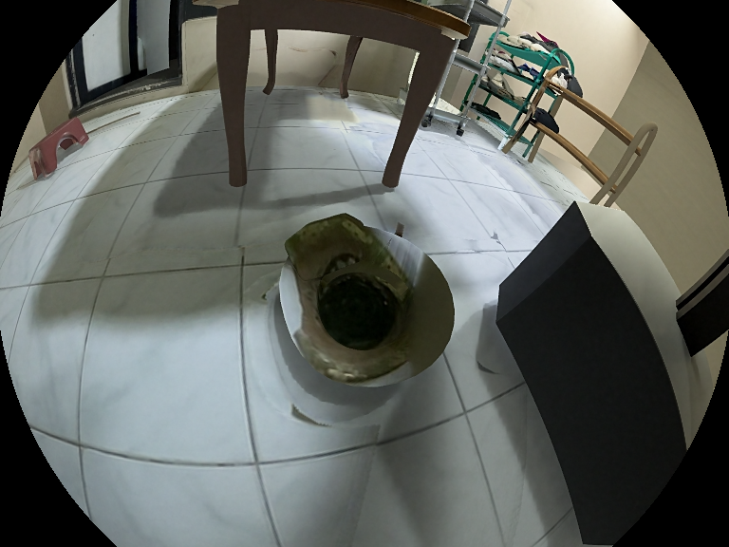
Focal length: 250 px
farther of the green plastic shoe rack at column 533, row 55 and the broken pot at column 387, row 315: the green plastic shoe rack
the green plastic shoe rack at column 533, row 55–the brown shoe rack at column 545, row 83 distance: 0.285 meters
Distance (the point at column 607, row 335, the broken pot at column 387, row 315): 0.307 meters
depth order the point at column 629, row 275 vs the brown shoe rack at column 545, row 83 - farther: the brown shoe rack at column 545, row 83
